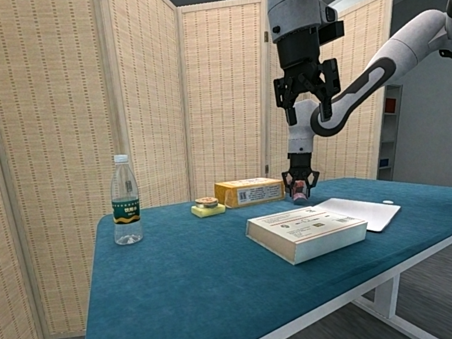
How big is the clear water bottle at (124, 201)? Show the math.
Real size ~ 18.8 cm
Opposite edges: (121, 162), (129, 243)
Size in the image = sqrt((129 - 121)**2 + (243 - 162)**2) = 81 px
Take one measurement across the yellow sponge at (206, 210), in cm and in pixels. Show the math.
Real size ~ 11.3 cm
Opposite edges: (191, 212), (225, 208)
Size in the image = sqrt((225 - 191)**2 + (212 - 208)**2) = 34 px
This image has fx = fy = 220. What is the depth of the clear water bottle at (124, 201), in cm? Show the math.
Distance = focal length * real size / size in the image = 220 * 18.8 / 81 = 51.1 cm
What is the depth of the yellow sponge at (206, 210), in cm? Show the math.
Distance = focal length * real size / size in the image = 220 * 11.3 / 34 = 73.1 cm
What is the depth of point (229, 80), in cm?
129.1
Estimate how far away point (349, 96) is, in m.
0.630
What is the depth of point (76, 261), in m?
1.023
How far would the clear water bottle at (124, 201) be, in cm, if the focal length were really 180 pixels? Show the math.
Distance = focal length * real size / size in the image = 180 * 18.8 / 81 = 41.8 cm
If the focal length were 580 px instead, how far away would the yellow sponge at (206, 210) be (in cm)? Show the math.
Distance = focal length * real size / size in the image = 580 * 11.3 / 34 = 192.8 cm
